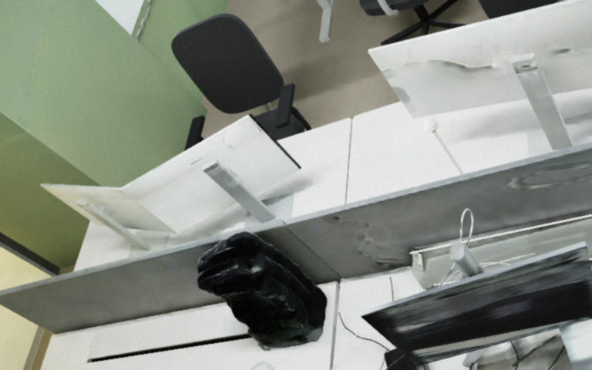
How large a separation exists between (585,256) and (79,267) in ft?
8.513

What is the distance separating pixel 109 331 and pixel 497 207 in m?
1.864

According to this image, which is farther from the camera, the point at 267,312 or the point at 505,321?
the point at 267,312

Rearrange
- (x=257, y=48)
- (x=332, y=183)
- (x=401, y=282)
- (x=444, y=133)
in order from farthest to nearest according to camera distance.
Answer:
(x=257, y=48), (x=332, y=183), (x=444, y=133), (x=401, y=282)

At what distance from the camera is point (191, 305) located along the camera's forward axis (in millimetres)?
2850

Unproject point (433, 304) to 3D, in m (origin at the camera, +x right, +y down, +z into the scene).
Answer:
(0.358, 0.310, 1.771)

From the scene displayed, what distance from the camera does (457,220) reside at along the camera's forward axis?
2.120 m

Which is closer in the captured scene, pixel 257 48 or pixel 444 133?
pixel 444 133

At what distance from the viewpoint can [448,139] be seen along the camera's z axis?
261.7cm

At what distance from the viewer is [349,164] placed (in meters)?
2.831

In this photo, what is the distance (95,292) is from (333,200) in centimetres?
106.2

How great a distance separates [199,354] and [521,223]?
1351 millimetres

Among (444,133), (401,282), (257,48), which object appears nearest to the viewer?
(401,282)

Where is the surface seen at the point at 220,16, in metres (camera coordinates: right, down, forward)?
(-0.366, -0.820, 3.313)

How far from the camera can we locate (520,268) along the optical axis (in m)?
1.642

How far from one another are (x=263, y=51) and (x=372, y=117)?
0.805 metres

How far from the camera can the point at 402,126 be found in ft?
9.139

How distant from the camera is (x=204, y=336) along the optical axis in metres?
2.733

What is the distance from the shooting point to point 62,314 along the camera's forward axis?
3.073 meters

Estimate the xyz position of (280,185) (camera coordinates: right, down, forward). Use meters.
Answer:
(-0.069, 0.002, 2.992)

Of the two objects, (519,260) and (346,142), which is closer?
(519,260)

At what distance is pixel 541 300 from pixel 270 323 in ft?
3.298

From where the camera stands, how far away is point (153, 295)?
2.808 m
